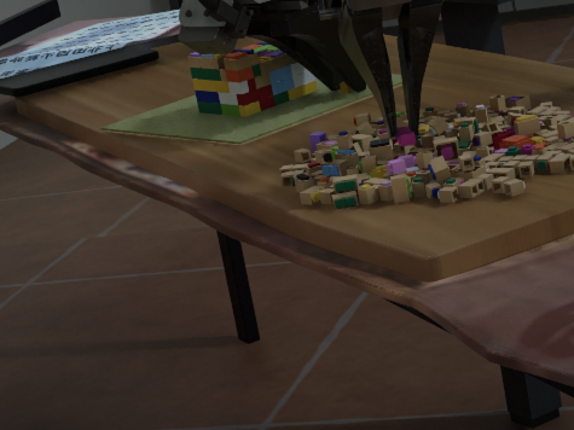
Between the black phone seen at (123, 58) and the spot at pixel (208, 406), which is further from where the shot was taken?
spot at pixel (208, 406)
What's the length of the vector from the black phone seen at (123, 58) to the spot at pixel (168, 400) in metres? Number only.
0.61
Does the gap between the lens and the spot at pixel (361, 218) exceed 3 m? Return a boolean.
False
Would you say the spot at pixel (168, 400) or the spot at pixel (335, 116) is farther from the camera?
spot at pixel (168, 400)
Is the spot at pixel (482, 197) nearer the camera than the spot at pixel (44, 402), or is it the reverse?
spot at pixel (482, 197)
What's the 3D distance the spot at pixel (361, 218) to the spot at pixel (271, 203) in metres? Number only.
0.10
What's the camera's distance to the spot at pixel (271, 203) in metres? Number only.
1.28
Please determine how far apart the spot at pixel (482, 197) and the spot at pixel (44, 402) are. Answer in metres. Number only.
1.32
